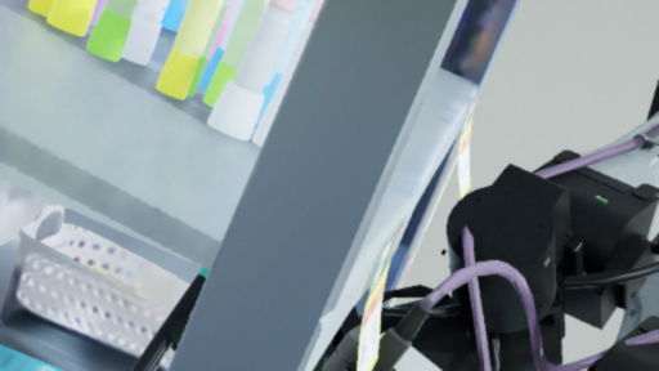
* **closest to lens, the green cylinder near column 110, row 34 or the point at column 548, row 311:** The green cylinder near column 110, row 34
* **farthest of the point at column 590, row 251 and the white cylinder near column 258, row 62:** The point at column 590, row 251
* **distance from the point at column 590, row 251 to the yellow glue tube near column 194, row 47:** 32.8 cm
* **depth reading for the yellow glue tube near column 194, row 47:** 103.8 cm
* **the point at column 138, row 342 range from camera:** 207.1 cm
